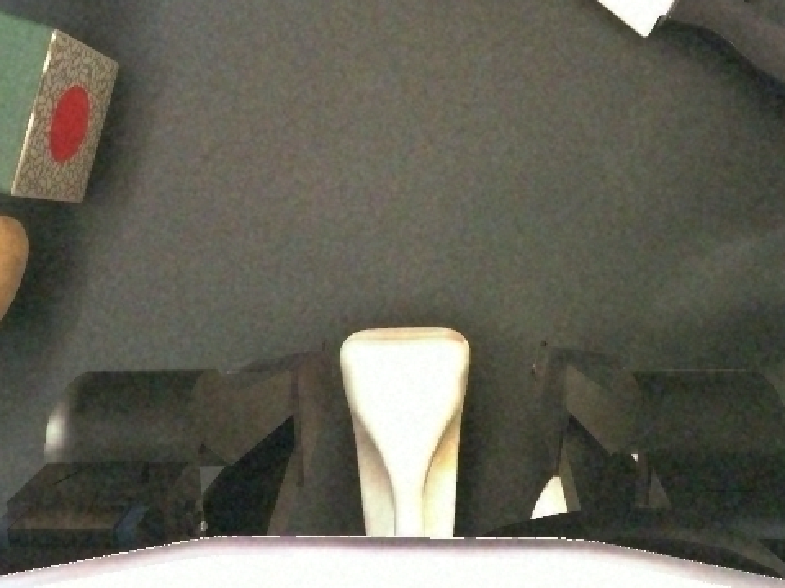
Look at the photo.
Operator: Please estimate the fingertips' distance from the toy paring knife near (741, 30).
[A] 0.111 m
[B] 0.063 m
[C] 0.345 m
[D] 0.196 m
Robot: A
Operator: gripper to the spot at (520, 40): go left or go right?
[A] right
[B] left
Robot: A
Operator: How far ahead, along the approach direction, is the spot at (520, 40) from the gripper fingers?
[A] 0.084 m
[B] 0.044 m
Robot: B
Operator: Vertically, in the tool's frame, how far is it from the tool tip's line to the spot at (520, 40)?
[A] 0.074 m up
[B] 0.074 m down
Robot: A
